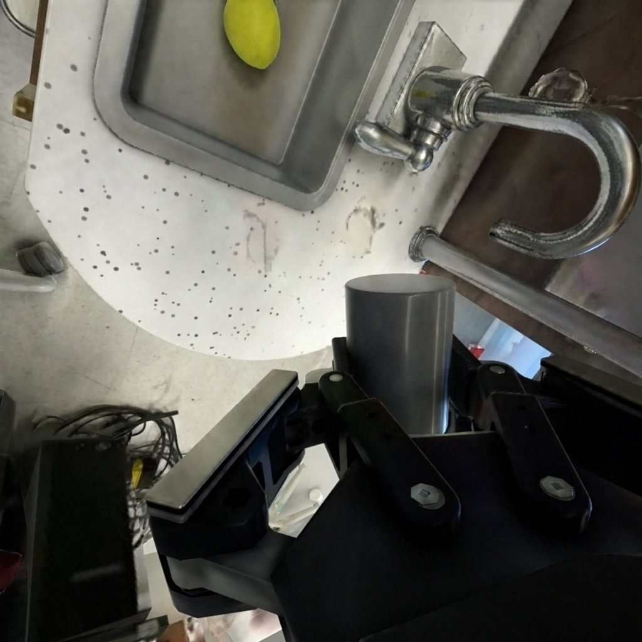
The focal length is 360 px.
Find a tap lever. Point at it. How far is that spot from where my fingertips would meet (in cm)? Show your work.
Where the fingertips would meet: pixel (390, 350), depth ≈ 17.0 cm
Tap lever: pixel (421, 157), depth ≈ 30.0 cm
Ahead = object depth − fingertip depth = 30.0 − 17.0 = 13.0 cm
Right of the fingertips ≈ 5.1 cm
Down from the fingertips ≈ -15.0 cm
Total distance = √(ahead² + right² + down²) = √(13.0² + 5.1² + (-15.0)²) = 20.5 cm
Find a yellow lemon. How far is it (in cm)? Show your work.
Pixel: (259, 50)
Opposite edges: (226, 34), (280, 34)
Size in pixels = 280 − 226 = 54 px
Real size ≈ 4.0 cm
Distance from the camera = focal length × real size / size in pixels = 360 × 4.0 / 54 = 26.7 cm
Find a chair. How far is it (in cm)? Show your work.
Pixel: (37, 255)
Opposite edges: (31, 247), (31, 291)
Size in pixels = 291 − 247 = 44 px
Real size ≈ 8.7 cm
Distance from the camera = focal length × real size / size in pixels = 360 × 8.7 / 44 = 71.2 cm
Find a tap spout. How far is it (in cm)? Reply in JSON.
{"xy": [584, 124], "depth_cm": 20.8}
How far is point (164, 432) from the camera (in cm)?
110.7
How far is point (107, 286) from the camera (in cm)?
27.5
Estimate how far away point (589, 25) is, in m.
0.341
